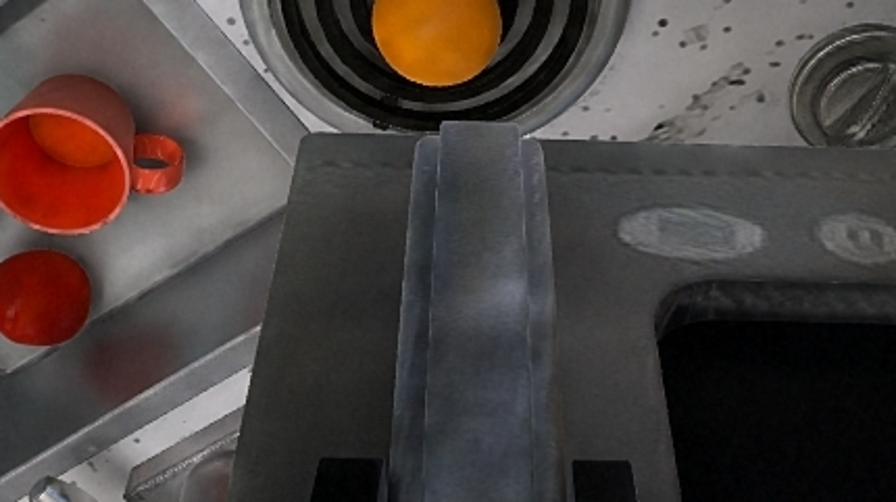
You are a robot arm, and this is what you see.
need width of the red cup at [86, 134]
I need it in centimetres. about 6.3 cm
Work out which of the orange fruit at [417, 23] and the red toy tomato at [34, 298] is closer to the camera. the orange fruit
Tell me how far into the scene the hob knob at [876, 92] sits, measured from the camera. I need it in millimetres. about 507 mm
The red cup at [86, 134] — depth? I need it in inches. about 23.8 in
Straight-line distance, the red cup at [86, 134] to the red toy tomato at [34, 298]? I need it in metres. about 0.075 m
